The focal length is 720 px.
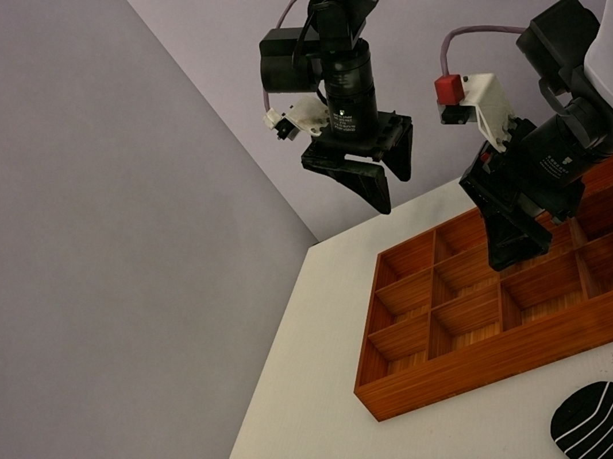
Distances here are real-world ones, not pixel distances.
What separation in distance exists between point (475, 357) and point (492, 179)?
0.184 m

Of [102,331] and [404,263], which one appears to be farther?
[404,263]

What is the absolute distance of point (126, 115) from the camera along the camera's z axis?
103.0 centimetres

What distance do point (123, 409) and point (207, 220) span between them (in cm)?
35.0

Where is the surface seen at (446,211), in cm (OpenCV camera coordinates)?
(20.6, -2.7, 106.5)

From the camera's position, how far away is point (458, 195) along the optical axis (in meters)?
1.080

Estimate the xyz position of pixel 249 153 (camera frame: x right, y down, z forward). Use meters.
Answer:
(-0.101, -0.133, 1.257)

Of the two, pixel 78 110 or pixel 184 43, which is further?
pixel 184 43

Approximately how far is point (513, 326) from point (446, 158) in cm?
49.0

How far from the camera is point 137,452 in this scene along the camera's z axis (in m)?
0.815

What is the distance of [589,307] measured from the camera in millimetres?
651

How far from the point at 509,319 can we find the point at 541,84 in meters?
0.254

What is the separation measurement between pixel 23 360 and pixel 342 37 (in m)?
0.475

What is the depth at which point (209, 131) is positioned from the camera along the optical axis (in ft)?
3.885

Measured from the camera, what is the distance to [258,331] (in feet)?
3.551

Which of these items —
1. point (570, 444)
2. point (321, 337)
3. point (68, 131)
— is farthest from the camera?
point (321, 337)

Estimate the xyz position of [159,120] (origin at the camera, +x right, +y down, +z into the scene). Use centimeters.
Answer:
(-22.3, -16.5, 108.8)

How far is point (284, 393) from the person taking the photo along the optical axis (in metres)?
0.947

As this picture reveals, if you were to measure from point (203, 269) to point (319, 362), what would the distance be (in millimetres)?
219

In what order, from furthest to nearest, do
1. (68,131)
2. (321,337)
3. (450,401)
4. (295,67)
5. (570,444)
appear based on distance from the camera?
(321,337), (68,131), (295,67), (450,401), (570,444)

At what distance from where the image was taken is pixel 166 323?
93.3 centimetres

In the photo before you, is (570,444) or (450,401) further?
(450,401)

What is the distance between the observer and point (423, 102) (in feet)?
3.691
